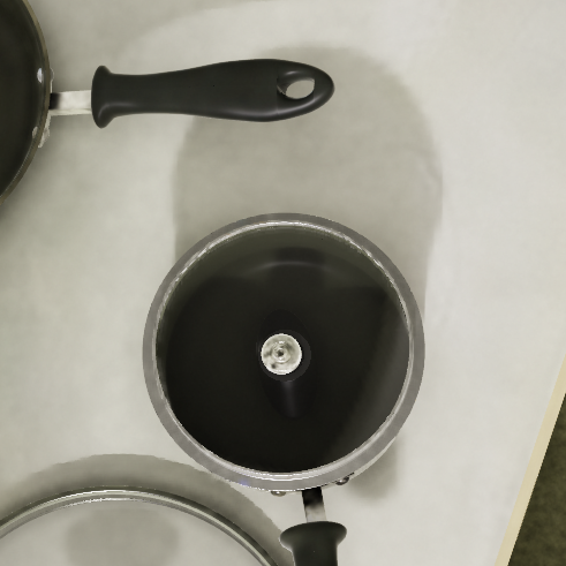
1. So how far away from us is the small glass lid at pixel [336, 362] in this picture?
4.3 feet
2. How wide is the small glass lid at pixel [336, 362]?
0.5 feet
